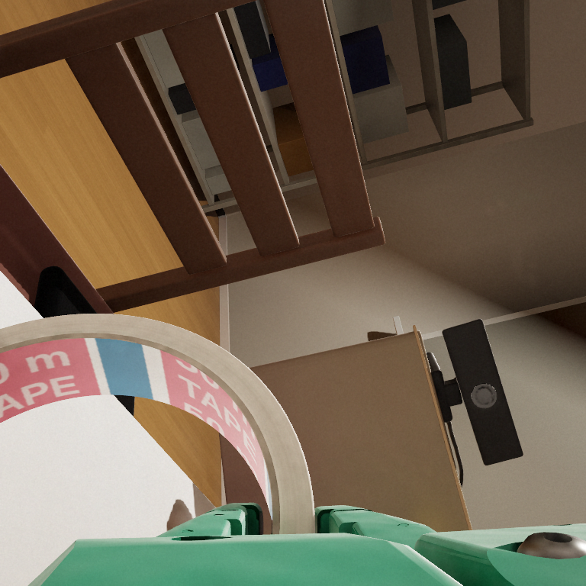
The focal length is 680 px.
* **3D dist the point at x=185, y=8 to the point at x=517, y=545:** 71.4cm.
* **sensor-to-point at x=291, y=437 distance:** 12.1cm.
* **the point at x=185, y=8 camera range:** 68.1cm.
* **distance from the point at x=26, y=160 to the point at x=168, y=175:** 117.7cm.
* **farther of the point at x=168, y=175 and the point at x=26, y=160:** The point at x=26, y=160.
* **the point at x=352, y=525 z distance from camera:** 10.1cm.
